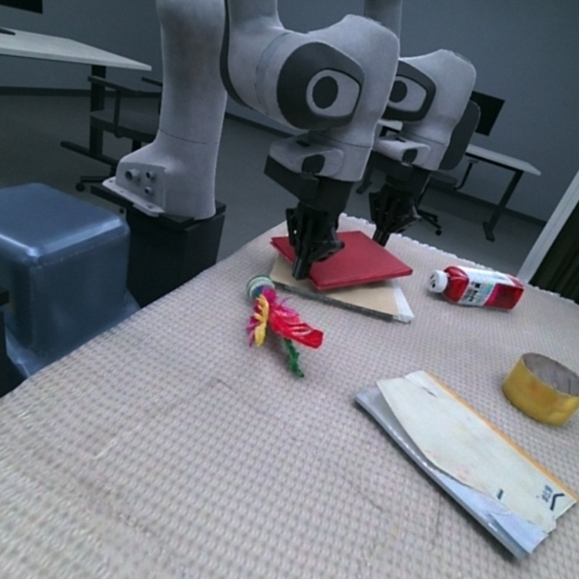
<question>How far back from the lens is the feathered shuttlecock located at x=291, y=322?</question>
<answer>51.4 cm</answer>
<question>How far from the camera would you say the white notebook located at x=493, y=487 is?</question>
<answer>41.7 cm</answer>
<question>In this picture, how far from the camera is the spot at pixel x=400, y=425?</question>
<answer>45.5 cm</answer>
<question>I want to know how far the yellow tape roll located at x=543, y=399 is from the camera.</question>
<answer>53.2 cm</answer>
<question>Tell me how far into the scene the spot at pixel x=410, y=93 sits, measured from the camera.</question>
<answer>66.9 cm</answer>
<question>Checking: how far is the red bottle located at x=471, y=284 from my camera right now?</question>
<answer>77.7 cm</answer>
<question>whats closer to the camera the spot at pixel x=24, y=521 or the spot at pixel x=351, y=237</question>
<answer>the spot at pixel x=24, y=521</answer>
